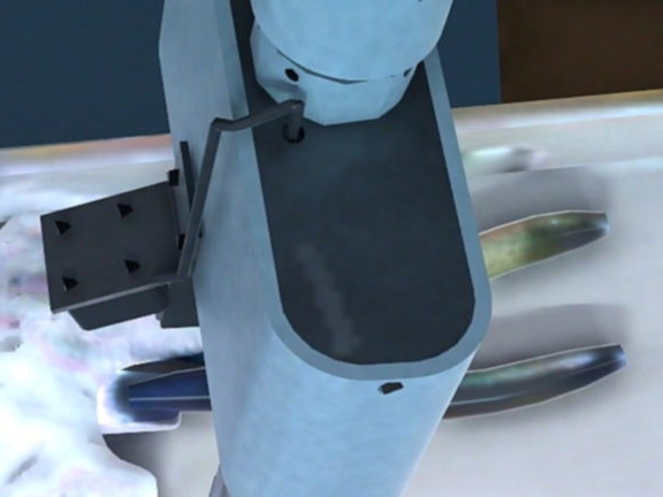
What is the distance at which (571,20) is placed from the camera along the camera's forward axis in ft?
3.045

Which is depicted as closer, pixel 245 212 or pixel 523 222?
pixel 245 212

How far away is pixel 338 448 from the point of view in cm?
49.4

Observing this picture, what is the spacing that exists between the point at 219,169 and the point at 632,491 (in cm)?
24.6

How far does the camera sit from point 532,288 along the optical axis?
0.743 metres

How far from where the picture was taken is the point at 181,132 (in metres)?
0.570

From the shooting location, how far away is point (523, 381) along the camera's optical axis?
711 millimetres

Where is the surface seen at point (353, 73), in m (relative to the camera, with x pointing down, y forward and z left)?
(-0.036, 0.477, -0.005)

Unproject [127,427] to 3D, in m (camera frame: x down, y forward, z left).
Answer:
(0.055, 0.709, 0.062)

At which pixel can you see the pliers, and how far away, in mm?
(580, 372), 715 mm

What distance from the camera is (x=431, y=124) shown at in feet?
1.649

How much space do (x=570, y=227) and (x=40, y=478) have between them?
18.6cm

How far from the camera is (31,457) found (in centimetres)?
69.3

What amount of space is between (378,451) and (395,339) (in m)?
0.036

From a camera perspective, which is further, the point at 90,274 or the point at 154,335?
the point at 154,335

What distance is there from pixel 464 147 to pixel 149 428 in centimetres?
13.6

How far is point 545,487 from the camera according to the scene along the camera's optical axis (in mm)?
711

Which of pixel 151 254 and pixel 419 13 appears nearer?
pixel 419 13
